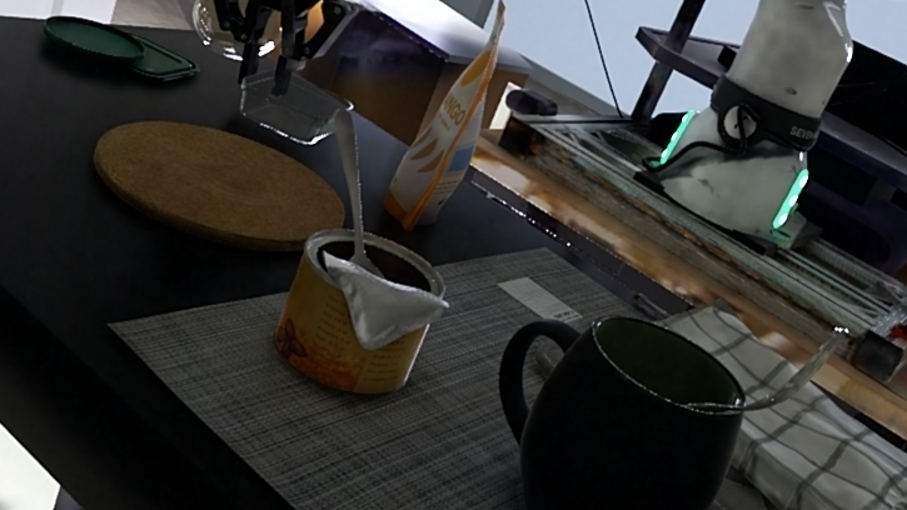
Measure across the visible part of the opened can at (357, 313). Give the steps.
Actual size ~ 8.1 cm
Edges: (290, 290), (424, 337)
Apparent size = sqrt((424 - 290)**2 + (337 - 290)**2) = 142 px
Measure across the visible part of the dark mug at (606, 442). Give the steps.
Actual size ~ 11.1 cm
Edges: (518, 442), (736, 442)
Apparent size = 736 - 518 = 218 px
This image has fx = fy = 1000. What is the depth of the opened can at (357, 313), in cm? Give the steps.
Distance from the camera = focal length * actual size / apparent size = 1000 * 8.1 / 142 = 57.0 cm
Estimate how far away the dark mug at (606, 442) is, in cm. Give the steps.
Distance from the camera = focal length * actual size / apparent size = 1000 * 11.1 / 218 = 50.9 cm
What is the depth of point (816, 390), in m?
0.751
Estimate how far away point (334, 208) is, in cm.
77.5
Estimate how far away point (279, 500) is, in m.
0.473
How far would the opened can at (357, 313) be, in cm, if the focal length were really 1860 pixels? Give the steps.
Distance from the camera = focal length * actual size / apparent size = 1860 * 8.1 / 142 = 106.1 cm
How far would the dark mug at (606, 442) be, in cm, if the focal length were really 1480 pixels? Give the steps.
Distance from the camera = focal length * actual size / apparent size = 1480 * 11.1 / 218 = 75.4 cm
